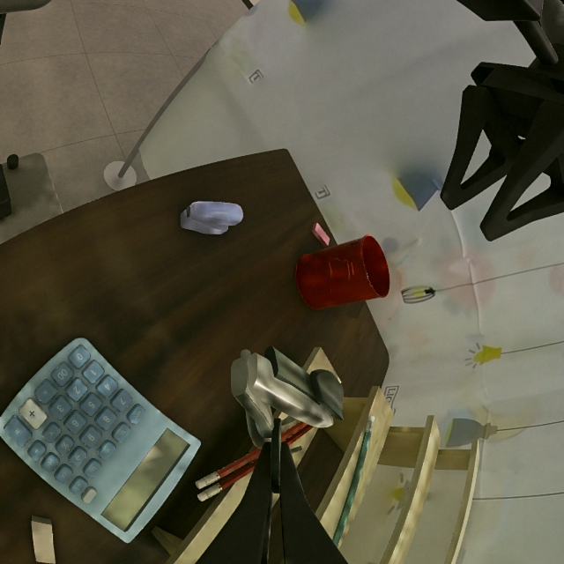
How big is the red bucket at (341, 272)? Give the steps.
Actual span ≈ 15.3 cm
Edges: (297, 290), (386, 262)
Span in the image = √((386 − 297)² + (290 − 262)²) = 93 px
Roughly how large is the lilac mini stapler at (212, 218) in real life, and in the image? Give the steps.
Actual span ≈ 7.3 cm
Edges: (180, 218), (242, 218)
Span in the image = 242 − 180 = 62 px
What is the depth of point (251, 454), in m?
0.23
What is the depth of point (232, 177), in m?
0.39
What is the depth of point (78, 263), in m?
0.21
